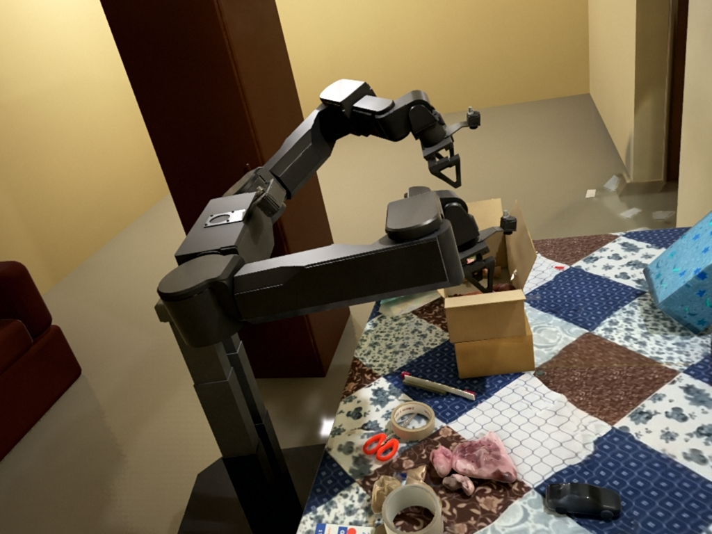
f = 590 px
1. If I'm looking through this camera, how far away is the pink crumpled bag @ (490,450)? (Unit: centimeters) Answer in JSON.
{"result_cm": 99.6}
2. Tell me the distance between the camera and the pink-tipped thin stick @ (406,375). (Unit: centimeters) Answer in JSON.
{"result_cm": 122.0}
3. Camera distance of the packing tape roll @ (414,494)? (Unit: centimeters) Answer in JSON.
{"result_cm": 91.9}
